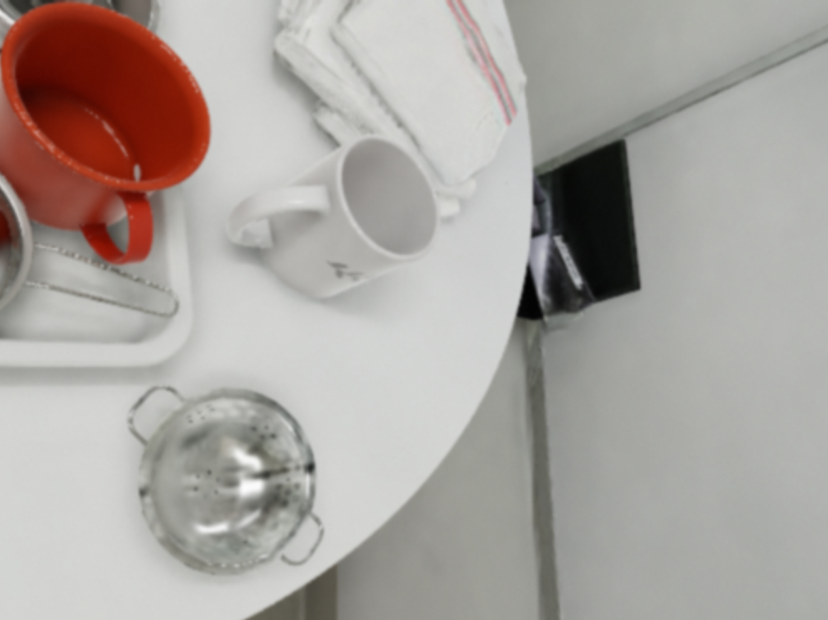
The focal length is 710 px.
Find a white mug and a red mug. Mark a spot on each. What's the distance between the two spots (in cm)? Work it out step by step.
White mug: pixel (359, 235), depth ≈ 41.8 cm
Red mug: pixel (74, 165), depth ≈ 31.3 cm
Offset across the image ≈ 10.3 cm
Depth offset = 41.8 - 31.3 = 10.5 cm
Distance = √(offset across the image² + depth offset²) = √(10.3² + 10.5²) = 14.7 cm
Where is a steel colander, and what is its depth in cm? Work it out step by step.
Pixel: (252, 515)
Edges: (212, 388), (241, 572)
Apparent size = √((241 - 212)² + (572 - 388)²) = 186 px
Physical size ≈ 10.0 cm
Depth = focal length × physical size / apparent size = 710 × 10.0 / 186 = 38.2 cm
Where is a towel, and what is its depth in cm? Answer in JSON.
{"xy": [461, 109], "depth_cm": 55.5}
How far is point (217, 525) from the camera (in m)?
0.41
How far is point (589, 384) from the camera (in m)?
0.90
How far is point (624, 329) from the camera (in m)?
0.87
